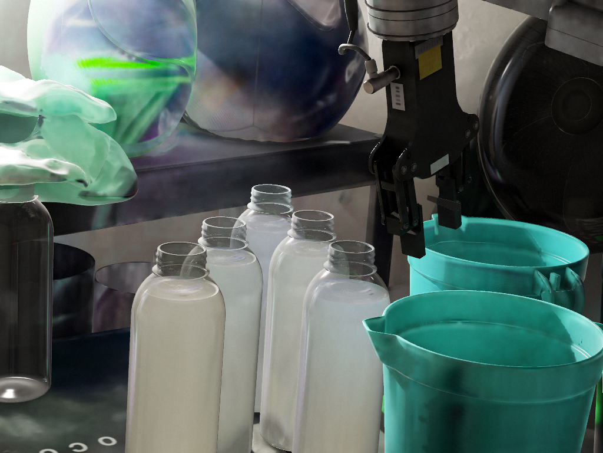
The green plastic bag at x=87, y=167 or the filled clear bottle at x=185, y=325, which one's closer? The filled clear bottle
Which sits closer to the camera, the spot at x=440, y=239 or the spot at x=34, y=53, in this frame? The spot at x=440, y=239
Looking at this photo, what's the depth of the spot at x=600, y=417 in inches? 41.8 inches
